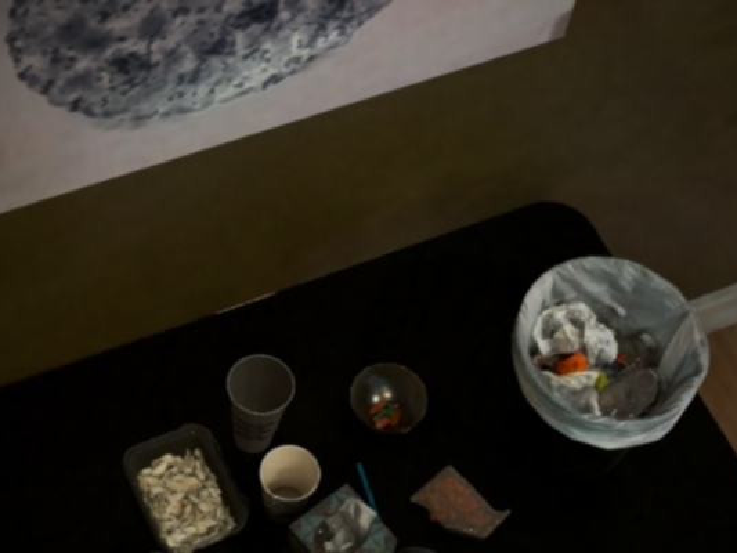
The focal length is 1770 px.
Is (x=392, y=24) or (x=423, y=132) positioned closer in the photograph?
(x=392, y=24)

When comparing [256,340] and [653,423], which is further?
[256,340]

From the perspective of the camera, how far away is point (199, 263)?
105.00 inches

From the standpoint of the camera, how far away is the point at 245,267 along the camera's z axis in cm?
274.1

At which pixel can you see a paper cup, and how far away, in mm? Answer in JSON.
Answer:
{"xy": [278, 474], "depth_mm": 2626}

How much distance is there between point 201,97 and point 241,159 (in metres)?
0.253

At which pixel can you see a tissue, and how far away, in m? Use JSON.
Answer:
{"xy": [353, 512], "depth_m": 2.503}

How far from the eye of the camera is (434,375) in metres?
2.797

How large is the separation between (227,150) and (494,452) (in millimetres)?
663

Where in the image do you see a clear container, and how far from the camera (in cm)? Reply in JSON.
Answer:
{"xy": [177, 441], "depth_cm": 262.6}

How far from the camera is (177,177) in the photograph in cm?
244.3

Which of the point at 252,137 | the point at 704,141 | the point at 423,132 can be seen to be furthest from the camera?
the point at 704,141

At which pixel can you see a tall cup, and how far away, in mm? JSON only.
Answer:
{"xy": [252, 376], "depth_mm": 2619}

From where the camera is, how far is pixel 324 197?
2.670 m

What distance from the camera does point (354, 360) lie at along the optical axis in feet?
9.165

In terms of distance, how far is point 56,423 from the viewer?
8.761 ft

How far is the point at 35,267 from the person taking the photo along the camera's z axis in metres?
2.470

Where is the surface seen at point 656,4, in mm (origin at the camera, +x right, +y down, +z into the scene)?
(429, -405, 2640)

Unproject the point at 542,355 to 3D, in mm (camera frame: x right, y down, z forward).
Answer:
(257, 117, 2614)

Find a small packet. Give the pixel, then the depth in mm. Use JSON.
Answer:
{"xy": [451, 488], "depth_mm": 2668}

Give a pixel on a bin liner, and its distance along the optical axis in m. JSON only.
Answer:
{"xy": [621, 295], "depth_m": 2.649}

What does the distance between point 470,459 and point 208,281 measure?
0.489 metres

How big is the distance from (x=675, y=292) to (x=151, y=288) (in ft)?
2.562
